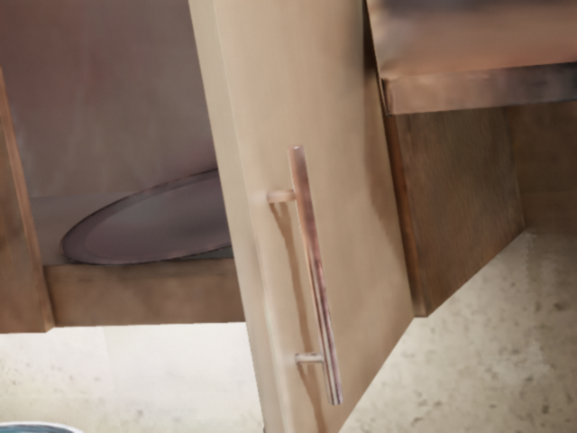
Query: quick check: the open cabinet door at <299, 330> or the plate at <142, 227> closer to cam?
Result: The open cabinet door
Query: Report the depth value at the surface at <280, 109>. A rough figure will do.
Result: 1.6 m
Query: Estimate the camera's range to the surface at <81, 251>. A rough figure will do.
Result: 2.1 m
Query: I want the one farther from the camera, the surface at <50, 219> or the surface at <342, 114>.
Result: The surface at <50, 219>
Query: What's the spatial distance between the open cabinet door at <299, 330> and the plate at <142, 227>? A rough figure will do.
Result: 0.6 m
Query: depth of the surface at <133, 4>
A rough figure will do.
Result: 2.3 m
